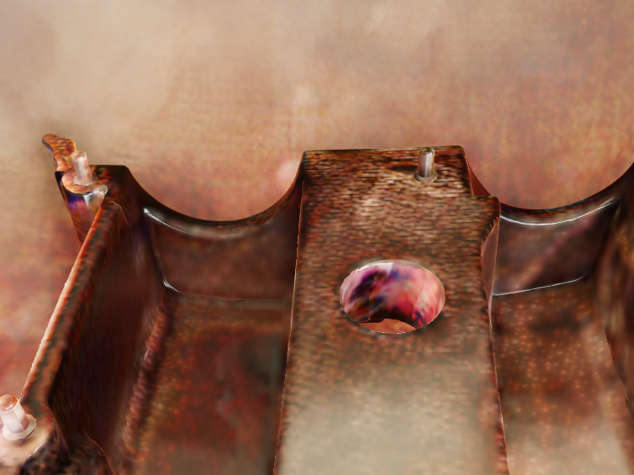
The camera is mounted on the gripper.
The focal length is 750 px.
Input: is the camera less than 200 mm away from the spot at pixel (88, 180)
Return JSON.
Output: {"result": false}
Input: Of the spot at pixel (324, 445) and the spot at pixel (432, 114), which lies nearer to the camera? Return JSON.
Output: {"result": "spot at pixel (324, 445)"}
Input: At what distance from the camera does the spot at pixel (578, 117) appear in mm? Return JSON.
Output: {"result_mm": 302}
